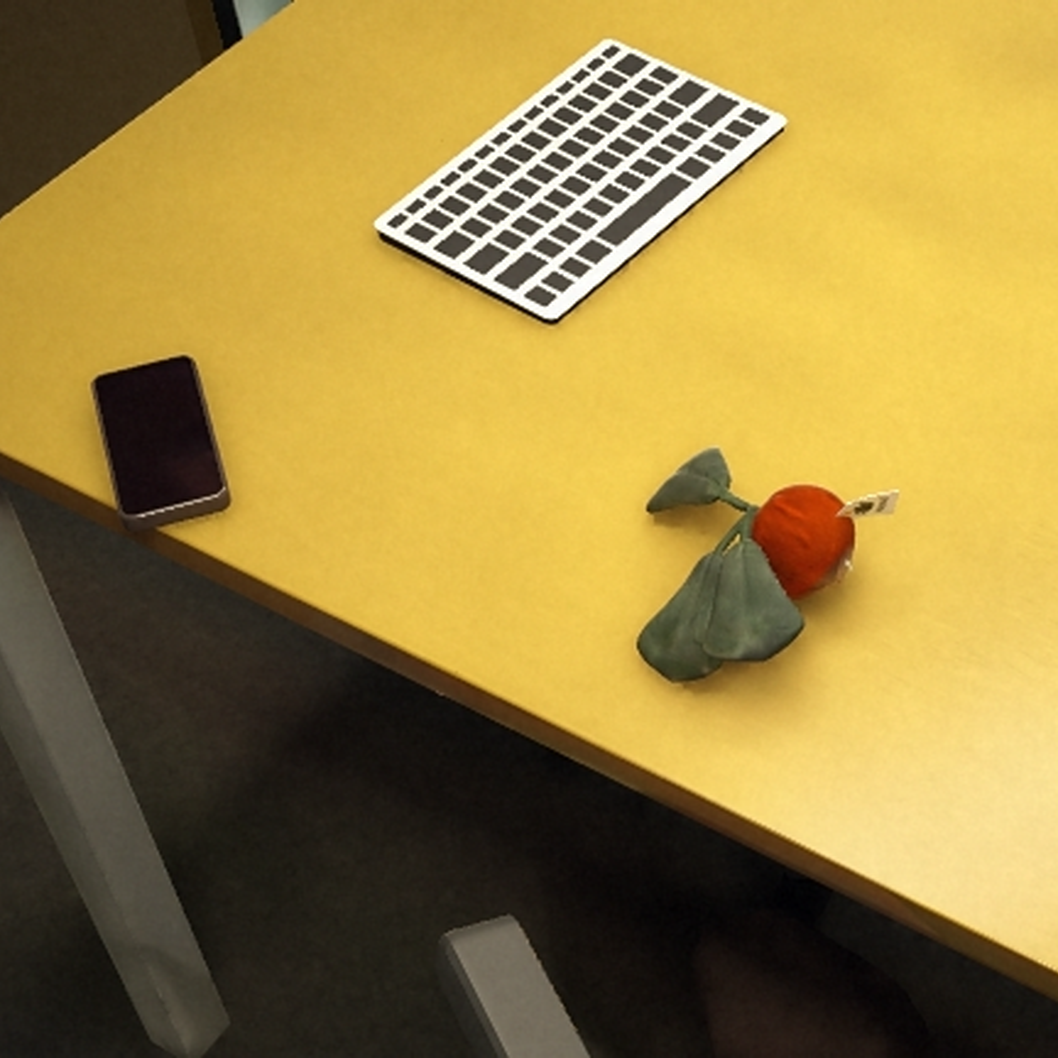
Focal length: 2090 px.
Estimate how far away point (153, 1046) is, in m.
2.30
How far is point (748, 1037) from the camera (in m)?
2.12
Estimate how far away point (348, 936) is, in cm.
239.3
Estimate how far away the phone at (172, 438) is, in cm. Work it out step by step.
Actual size ≈ 7.5 cm
Opposite edges: (105, 456), (212, 429)
Size in the image = √((212 − 105)² + (456 − 429)²) = 110 px
Depth = focal length × actual size ÷ size in the image = 2090 × 7.5 ÷ 110 = 142.5 cm
